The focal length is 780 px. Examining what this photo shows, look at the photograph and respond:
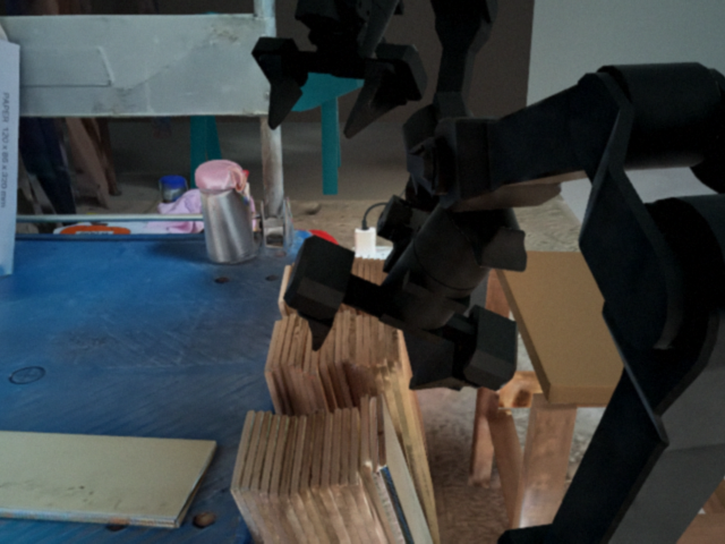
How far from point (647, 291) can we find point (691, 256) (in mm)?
16

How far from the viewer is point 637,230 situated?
0.760ft

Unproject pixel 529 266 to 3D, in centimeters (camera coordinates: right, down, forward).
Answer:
(18.0, -0.5, 83.7)

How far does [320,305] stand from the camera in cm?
57.0

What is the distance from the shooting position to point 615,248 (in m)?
0.246

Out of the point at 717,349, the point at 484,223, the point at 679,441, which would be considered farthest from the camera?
the point at 484,223

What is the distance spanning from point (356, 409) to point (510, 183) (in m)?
0.363

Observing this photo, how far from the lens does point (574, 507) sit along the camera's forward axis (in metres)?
0.347

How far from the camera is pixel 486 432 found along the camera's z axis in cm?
93.2

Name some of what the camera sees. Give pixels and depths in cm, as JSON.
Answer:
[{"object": "brown wooden slat", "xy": [304, 492], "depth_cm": 60.7}, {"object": "steel thermos", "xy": [236, 244], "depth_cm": 114.8}]

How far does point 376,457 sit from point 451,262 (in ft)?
0.696

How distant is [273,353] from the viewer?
791 mm

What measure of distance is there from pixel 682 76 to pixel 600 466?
0.511 ft

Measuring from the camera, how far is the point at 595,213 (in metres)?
0.258

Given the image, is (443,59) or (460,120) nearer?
(460,120)

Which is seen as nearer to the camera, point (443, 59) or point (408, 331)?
point (408, 331)

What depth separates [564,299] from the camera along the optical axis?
0.762 meters

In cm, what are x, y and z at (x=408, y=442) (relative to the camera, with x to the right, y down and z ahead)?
(4.8, 17.9, 81.7)
